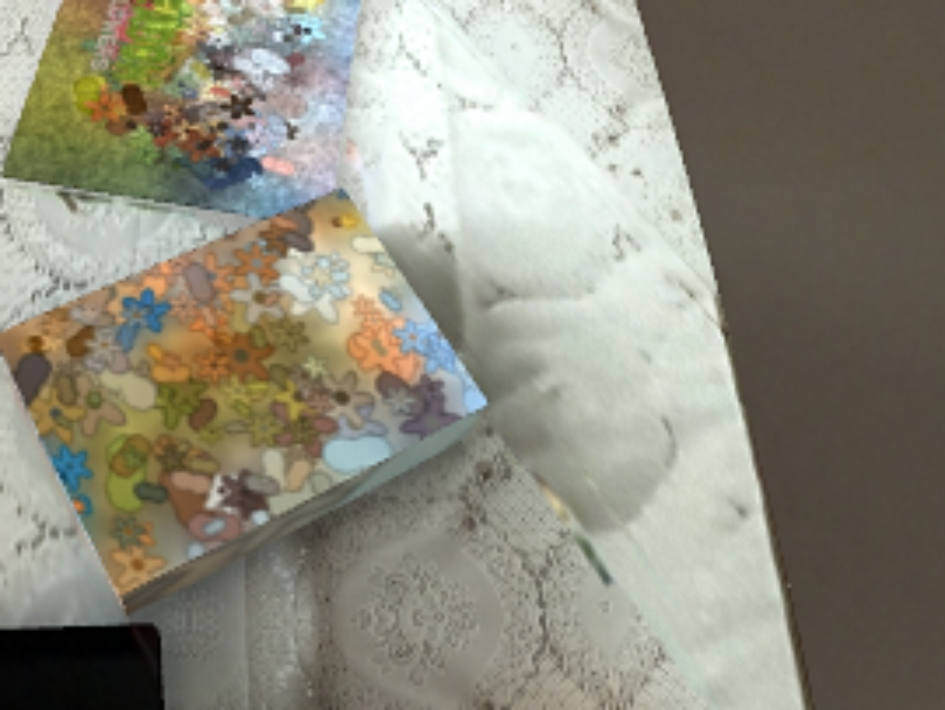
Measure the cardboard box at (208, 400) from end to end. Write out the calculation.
Physical size: about 21.5 cm
Edges: (56, 477), (415, 297)
Apparent size = sqrt((415 - 56)^2 + (477 - 297)^2) = 402 px
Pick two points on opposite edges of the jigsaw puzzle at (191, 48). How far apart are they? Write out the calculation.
Physical size: about 21.5 cm
Edges: (52, 27), (349, 72)
Apparent size = sqrt((349 - 52)^2 + (72 - 27)^2) = 300 px
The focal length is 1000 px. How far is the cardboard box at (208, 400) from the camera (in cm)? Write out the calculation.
Depth = focal length * physical size / apparent size = 1000 * 21.5 / 402 = 53.5 cm
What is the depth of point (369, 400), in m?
0.519
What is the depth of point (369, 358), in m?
0.531
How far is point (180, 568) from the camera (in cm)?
46.3
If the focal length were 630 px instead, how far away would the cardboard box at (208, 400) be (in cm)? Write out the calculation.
Depth = focal length * physical size / apparent size = 630 * 21.5 / 402 = 33.7 cm
